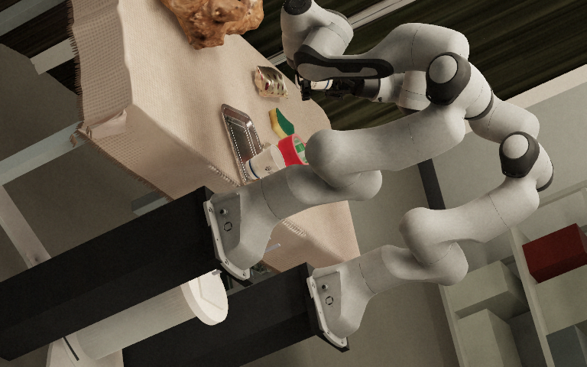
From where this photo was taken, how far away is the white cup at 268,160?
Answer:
Measured from the camera, the white cup at 268,160 is 357 centimeters away.
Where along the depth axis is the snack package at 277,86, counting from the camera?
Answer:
Along the camera's viewing axis, the snack package at 277,86 is 395 centimeters out.
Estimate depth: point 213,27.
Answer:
Point 213,27 lies at roughly 357 centimeters from the camera.
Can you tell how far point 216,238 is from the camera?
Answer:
The camera is separated from point 216,238 by 320 centimeters.
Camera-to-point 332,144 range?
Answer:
Point 332,144 lies at roughly 308 centimeters from the camera.
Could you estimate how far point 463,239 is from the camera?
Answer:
Point 463,239 has a depth from the camera of 351 centimeters.
